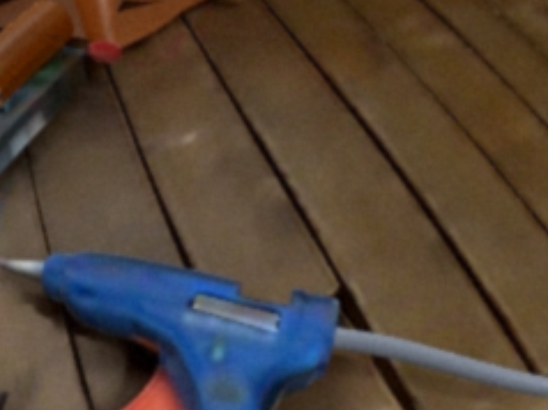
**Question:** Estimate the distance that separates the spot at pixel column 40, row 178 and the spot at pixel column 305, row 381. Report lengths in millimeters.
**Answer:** 149

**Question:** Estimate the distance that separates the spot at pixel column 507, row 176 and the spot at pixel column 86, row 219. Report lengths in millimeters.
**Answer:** 195

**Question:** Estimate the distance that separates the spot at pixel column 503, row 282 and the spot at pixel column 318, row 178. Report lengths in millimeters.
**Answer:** 91

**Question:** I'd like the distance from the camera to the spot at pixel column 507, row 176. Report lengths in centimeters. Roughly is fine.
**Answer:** 27

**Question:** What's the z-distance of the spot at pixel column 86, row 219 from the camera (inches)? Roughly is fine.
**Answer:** 9

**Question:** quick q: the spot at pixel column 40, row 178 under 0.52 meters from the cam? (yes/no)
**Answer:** Yes.

